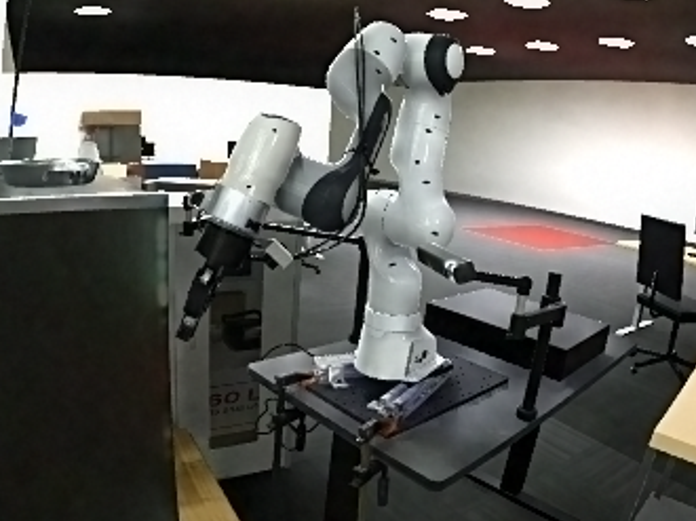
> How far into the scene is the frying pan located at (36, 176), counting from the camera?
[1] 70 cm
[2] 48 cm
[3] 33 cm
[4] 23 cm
[2] 48 cm
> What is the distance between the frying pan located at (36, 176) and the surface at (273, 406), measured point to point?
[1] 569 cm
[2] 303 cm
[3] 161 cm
[3] 161 cm
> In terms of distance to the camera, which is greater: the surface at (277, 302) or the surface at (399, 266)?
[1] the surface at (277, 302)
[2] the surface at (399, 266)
[1] the surface at (277, 302)
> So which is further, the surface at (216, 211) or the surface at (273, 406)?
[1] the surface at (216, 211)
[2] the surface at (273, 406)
[2] the surface at (273, 406)
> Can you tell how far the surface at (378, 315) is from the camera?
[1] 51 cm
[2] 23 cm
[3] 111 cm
[3] 111 cm
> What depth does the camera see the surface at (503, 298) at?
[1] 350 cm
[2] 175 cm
[2] 175 cm
